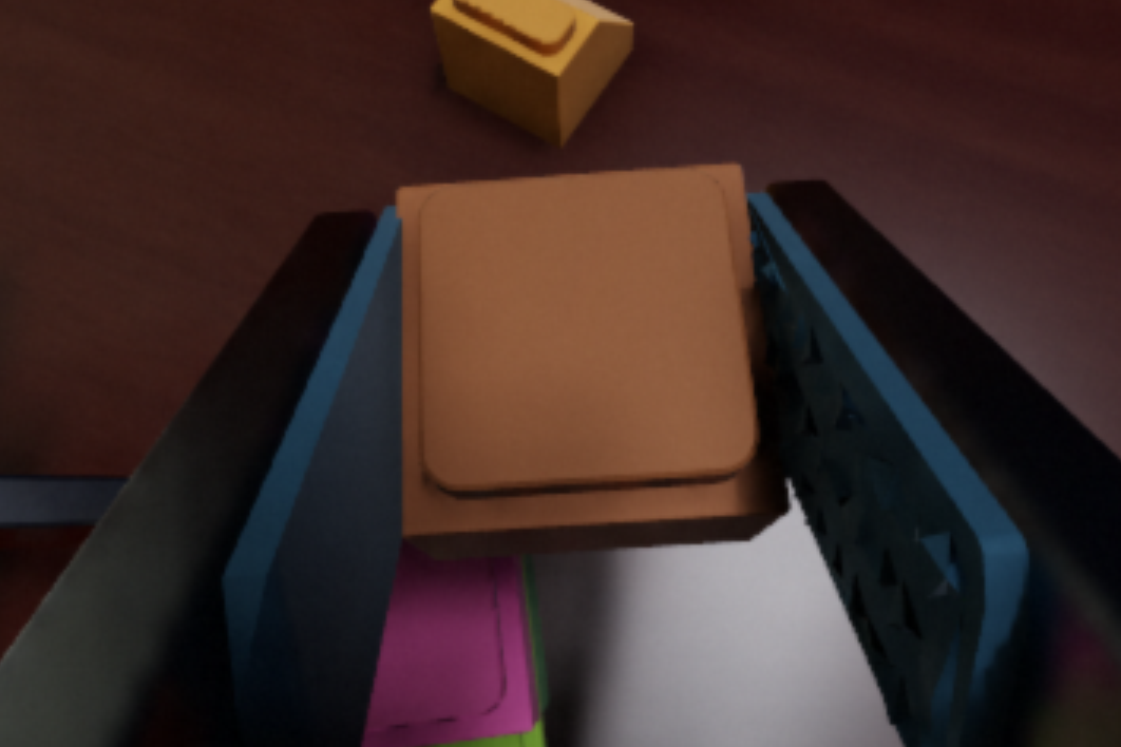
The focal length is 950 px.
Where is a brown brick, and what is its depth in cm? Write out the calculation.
Location: (552, 343)
Edges: (575, 174), (598, 550)
Size in the image = sqrt((598 - 575)**2 + (550 - 174)**2) = 377 px
Actual size ~ 3.3 cm
Depth = focal length * actual size / size in the image = 950 * 3.3 / 377 = 8.3 cm
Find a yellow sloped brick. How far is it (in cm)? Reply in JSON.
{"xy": [495, 26], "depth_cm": 19.3}
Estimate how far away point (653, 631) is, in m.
0.18
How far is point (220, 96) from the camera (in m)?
0.23
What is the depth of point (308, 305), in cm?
7.0
